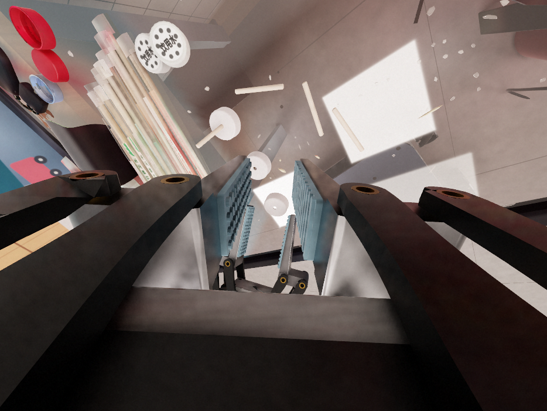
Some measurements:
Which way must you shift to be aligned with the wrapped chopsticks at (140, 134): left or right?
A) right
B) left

B

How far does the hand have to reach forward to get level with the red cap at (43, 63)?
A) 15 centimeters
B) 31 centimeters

A

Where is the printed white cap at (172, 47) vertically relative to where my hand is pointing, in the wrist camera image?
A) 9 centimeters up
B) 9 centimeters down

A

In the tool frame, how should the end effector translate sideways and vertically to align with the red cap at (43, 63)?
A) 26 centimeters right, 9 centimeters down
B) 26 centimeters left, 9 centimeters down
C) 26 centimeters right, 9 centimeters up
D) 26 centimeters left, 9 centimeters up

D

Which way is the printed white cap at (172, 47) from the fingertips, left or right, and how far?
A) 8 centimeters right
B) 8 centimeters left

B

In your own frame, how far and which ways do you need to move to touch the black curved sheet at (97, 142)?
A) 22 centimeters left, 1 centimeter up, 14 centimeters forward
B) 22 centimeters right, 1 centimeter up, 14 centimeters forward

A

